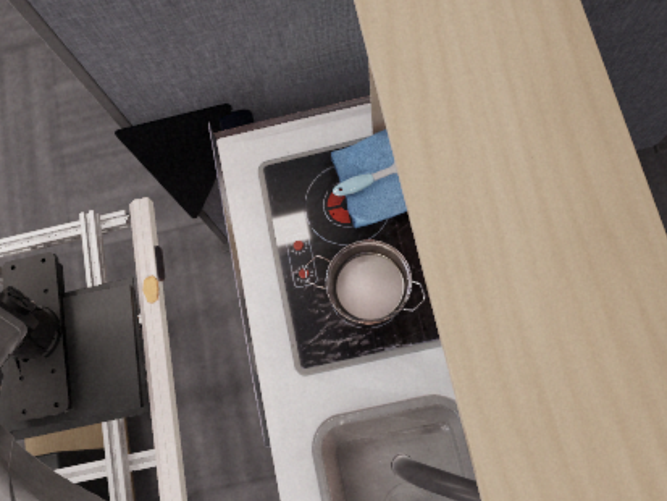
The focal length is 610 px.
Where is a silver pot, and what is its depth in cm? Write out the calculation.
Pixel: (360, 282)
Endpoints: (328, 296), (410, 267)
Span in pixels = √((410 − 328)² + (296 − 267)²) = 87 px
Physical span ≈ 10.0 cm
Distance from the camera = focal length × physical span ÷ span in pixels = 610 × 10.0 ÷ 87 = 70.1 cm
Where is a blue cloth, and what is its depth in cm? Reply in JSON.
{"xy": [375, 197], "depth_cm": 75.2}
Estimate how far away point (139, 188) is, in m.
1.515
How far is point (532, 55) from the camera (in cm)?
31.4
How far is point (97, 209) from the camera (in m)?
1.515
